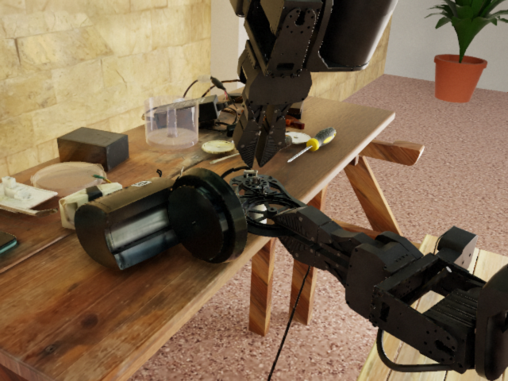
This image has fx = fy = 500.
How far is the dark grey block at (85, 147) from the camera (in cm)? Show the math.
True size ≈ 13.1 cm
Opposite edges: (57, 142), (129, 155)
Size in pixels = √((129 - 57)² + (155 - 142)²) = 73 px
Distance = focal length × true size / size in pixels = 500 × 13.1 / 73 = 89.7 cm
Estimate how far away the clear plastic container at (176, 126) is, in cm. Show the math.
True size ≈ 11.0 cm
Opposite edges: (144, 122), (198, 122)
Size in pixels = 198 - 144 = 54 px
Distance = focal length × true size / size in pixels = 500 × 11.0 / 54 = 101.9 cm
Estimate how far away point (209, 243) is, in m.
0.615
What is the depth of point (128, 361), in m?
0.504
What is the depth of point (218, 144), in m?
1.023
